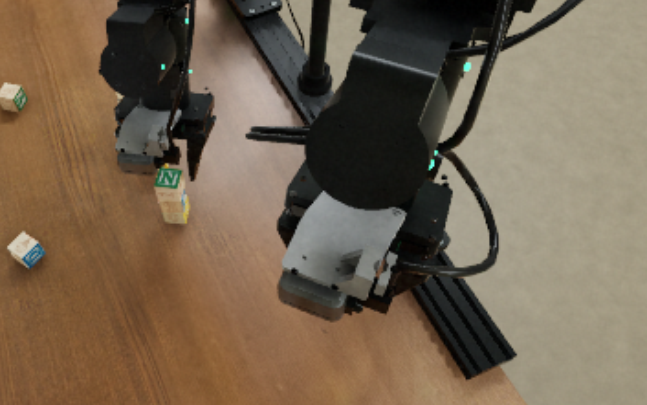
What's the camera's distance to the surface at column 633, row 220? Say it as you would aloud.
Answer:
One hundred seventy-four centimetres.
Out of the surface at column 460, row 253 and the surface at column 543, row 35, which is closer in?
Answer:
The surface at column 460, row 253.
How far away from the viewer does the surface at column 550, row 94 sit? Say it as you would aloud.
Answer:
Two hundred centimetres.
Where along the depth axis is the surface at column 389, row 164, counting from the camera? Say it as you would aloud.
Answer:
Twenty-six centimetres.
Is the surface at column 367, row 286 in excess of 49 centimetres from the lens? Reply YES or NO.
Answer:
NO.
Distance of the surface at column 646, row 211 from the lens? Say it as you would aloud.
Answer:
One hundred seventy-six centimetres.
